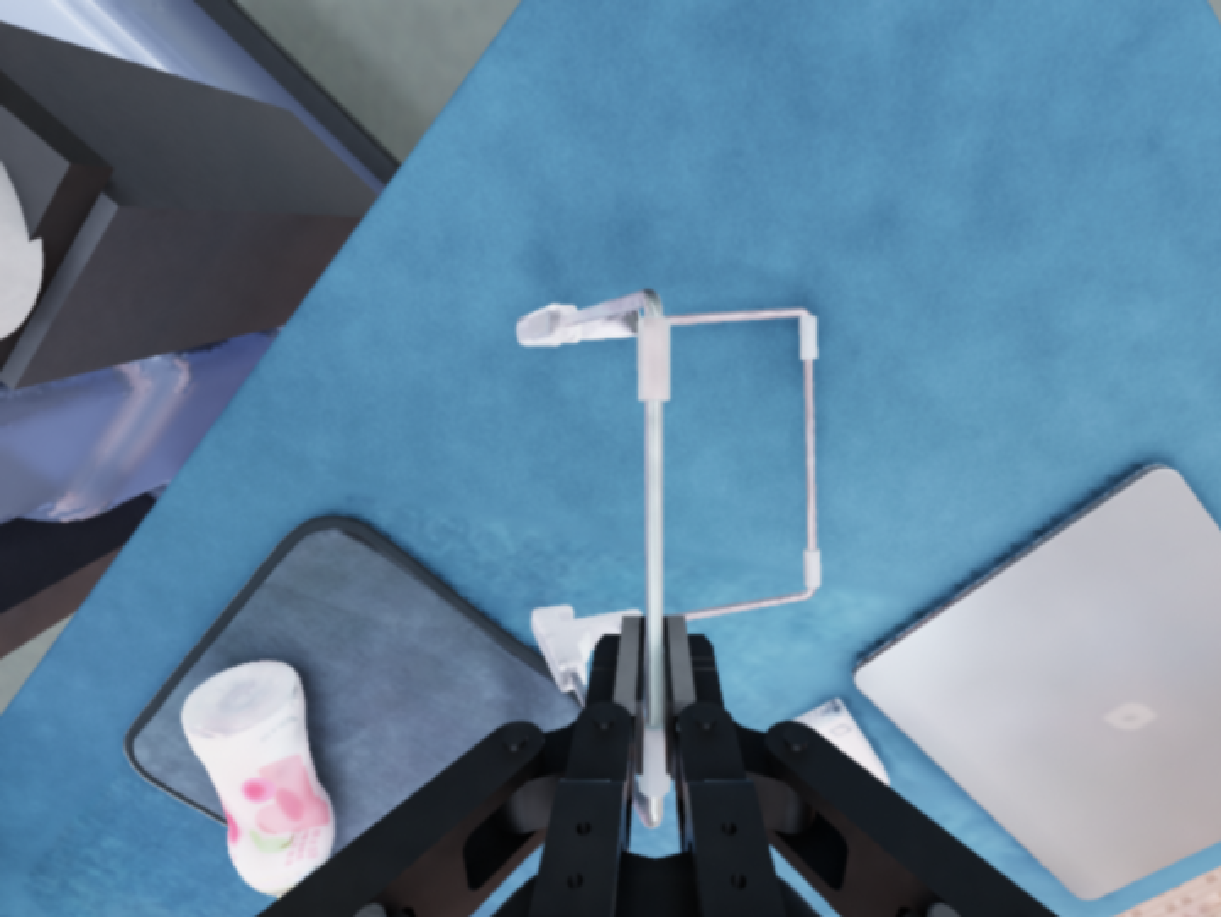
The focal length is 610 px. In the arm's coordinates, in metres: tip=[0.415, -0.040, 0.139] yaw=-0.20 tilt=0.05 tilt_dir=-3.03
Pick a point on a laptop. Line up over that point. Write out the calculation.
Laptop: pixel (1149, 721)
Where the gripper would land: (666, 436)
Offset right in the image ~ 0.315 m
Offset up in the image ~ -0.185 m
Image right, in the arm's axes = (cos(yaw), sin(yaw)) = (cos(-0.20), sin(-0.20)) = (0.980, -0.199)
Image up, in the arm's axes = (-sin(yaw), cos(yaw)) = (0.199, 0.980)
Move = offset right * image right + offset up * image up = 0.315 * (0.980, -0.199) + (-0.185) * (0.199, 0.980) = (0.272, -0.244) m
New position = tip + move = (0.415, -0.040) + (0.272, -0.244) = (0.687, -0.284) m
Distance to move = sqrt(0.272**2 + (-0.244)**2) = 0.365 m
Lined up before the move (within 0.02 m)? 0.365 >= 0.02, so no
